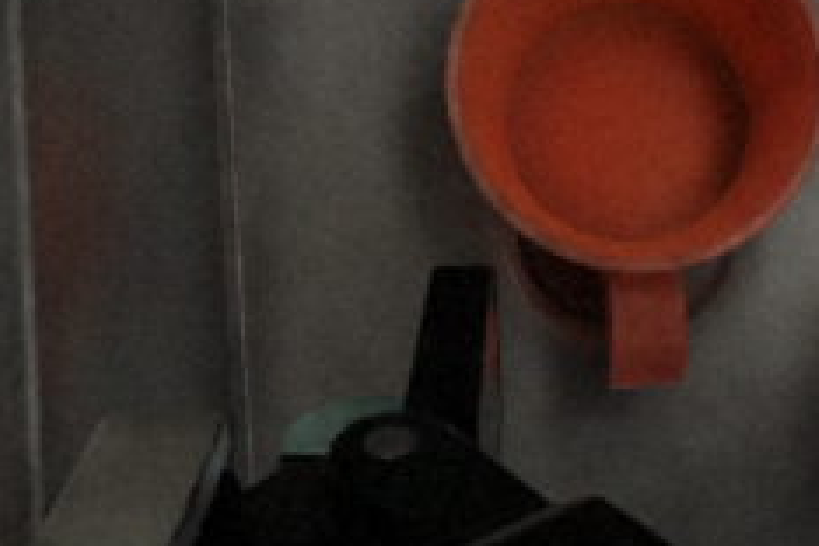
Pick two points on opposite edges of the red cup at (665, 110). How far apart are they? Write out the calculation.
Real span ≈ 5.7 cm
Edges: (504, 219), (818, 8)
Apparent span = √((818 − 504)² + (219 − 8)²) = 378 px
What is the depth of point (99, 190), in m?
0.19
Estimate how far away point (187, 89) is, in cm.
22.6
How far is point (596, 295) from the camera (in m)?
0.24
